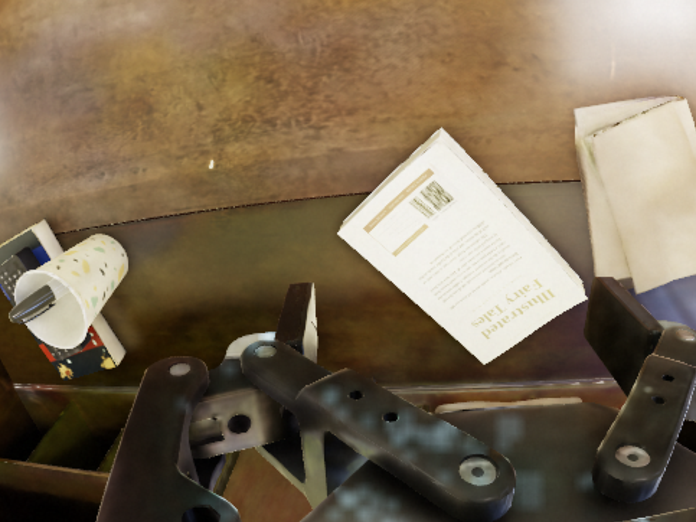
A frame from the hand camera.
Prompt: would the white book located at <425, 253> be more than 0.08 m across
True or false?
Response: True.

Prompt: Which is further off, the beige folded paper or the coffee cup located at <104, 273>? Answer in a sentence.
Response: Ranking the beige folded paper and the coffee cup located at <104, 273> by depth, the farther comes out as the coffee cup.

